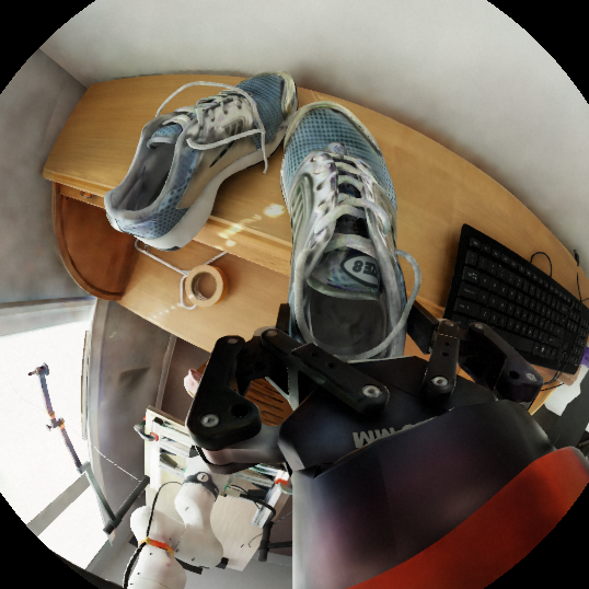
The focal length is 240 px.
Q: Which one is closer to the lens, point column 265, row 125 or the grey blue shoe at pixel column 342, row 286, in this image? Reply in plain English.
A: Looking at point column 265, row 125 and the grey blue shoe at pixel column 342, row 286, what sits nearer the lens is the grey blue shoe at pixel column 342, row 286.
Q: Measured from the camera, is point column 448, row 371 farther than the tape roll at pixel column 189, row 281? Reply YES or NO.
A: NO
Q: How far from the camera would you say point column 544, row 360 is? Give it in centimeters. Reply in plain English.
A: From the lens, point column 544, row 360 is about 23.9 centimetres away.
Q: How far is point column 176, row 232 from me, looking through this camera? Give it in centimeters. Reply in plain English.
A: Point column 176, row 232 appears at a camera distance of 22.7 centimetres.
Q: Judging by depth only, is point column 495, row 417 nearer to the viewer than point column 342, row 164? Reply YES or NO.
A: YES
